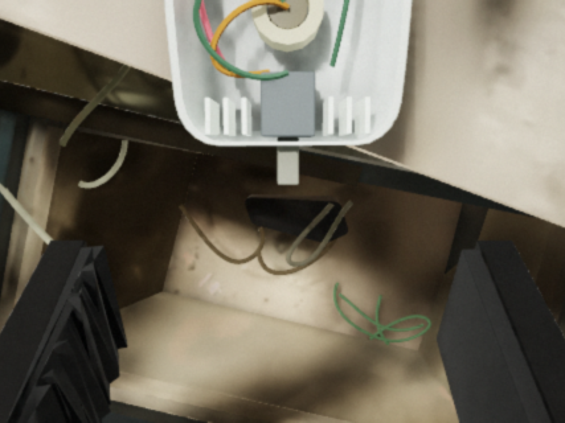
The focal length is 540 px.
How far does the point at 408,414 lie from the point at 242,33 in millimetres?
411

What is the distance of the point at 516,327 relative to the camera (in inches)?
3.31

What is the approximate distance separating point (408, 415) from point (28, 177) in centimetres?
35.2

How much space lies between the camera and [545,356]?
8.0cm

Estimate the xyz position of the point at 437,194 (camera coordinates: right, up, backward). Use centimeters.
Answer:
(9.9, 1.1, -34.6)

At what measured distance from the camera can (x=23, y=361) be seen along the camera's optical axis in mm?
79

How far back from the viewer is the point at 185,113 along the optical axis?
0.378 ft

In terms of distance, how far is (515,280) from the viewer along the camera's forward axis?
92 millimetres

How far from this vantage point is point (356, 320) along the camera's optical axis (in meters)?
0.669

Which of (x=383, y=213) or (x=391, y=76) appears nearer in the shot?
(x=391, y=76)

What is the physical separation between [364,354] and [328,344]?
4.1cm

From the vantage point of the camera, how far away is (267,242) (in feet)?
2.151

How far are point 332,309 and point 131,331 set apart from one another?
26.2 cm

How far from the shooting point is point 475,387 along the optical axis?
0.093 meters

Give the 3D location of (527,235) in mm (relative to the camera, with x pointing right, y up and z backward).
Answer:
(204, -20, -448)

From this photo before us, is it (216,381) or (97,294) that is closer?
(97,294)

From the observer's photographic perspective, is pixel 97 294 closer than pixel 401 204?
Yes

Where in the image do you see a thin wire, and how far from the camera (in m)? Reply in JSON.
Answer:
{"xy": [197, 12], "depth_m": 0.111}
